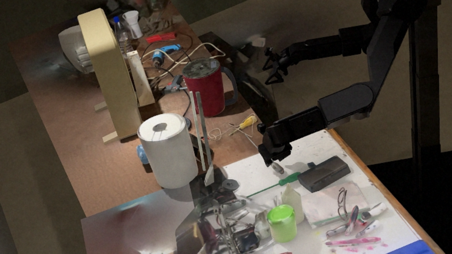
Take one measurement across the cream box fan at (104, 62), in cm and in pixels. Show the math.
Real span ≈ 54.4 cm
Edges: (90, 11), (125, 137)
Span in pixels = sqrt((125 - 90)^2 + (137 - 11)^2) = 131 px
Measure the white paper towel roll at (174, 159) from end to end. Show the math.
Real span ≈ 27.2 cm
Edges: (156, 115), (185, 185)
Span in pixels = sqrt((185 - 156)^2 + (185 - 115)^2) = 76 px
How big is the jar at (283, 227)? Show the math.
Real span ≈ 11.3 cm
Edges: (277, 205), (288, 241)
Span in pixels = sqrt((288 - 277)^2 + (241 - 205)^2) = 38 px
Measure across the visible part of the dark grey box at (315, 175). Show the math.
Real span ≈ 17.0 cm
Edges: (300, 184), (342, 160)
Span in pixels = sqrt((342 - 300)^2 + (184 - 160)^2) = 48 px
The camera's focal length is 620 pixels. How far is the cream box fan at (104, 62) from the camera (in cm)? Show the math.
Distance from the camera = focal length * real span / span in pixels = 620 * 54.4 / 131 = 257.5 cm
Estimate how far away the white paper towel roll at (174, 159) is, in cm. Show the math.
Distance from the camera = focal length * real span / span in pixels = 620 * 27.2 / 76 = 221.9 cm
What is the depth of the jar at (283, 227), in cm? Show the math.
Distance from the camera = focal length * real span / span in pixels = 620 * 11.3 / 38 = 184.4 cm
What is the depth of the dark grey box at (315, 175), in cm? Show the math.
Distance from the camera = focal length * real span / span in pixels = 620 * 17.0 / 48 = 219.6 cm
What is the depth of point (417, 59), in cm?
230.9
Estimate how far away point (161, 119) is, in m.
2.211
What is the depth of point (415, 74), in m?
2.433
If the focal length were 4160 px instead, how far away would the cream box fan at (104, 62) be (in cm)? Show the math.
Distance from the camera = focal length * real span / span in pixels = 4160 * 54.4 / 131 = 1727.5 cm
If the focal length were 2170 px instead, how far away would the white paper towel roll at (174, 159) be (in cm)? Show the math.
Distance from the camera = focal length * real span / span in pixels = 2170 * 27.2 / 76 = 776.6 cm
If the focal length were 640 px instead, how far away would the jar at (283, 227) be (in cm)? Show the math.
Distance from the camera = focal length * real span / span in pixels = 640 * 11.3 / 38 = 190.3 cm
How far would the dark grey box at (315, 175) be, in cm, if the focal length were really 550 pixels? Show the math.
Distance from the camera = focal length * real span / span in pixels = 550 * 17.0 / 48 = 194.8 cm
